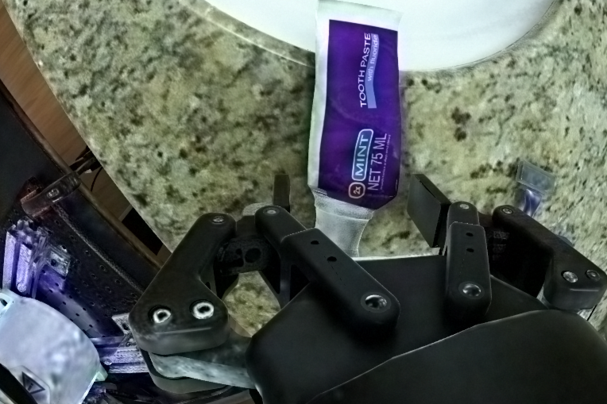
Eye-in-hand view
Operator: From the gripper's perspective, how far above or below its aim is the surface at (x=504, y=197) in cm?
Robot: Estimate: 2.1 centimeters down.
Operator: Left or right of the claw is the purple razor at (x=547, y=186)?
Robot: Right.
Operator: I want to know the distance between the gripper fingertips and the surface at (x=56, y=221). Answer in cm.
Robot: The gap is 35.4 centimeters.
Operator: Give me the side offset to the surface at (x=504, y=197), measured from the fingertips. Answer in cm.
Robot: Maybe 12.2 centimeters to the right.
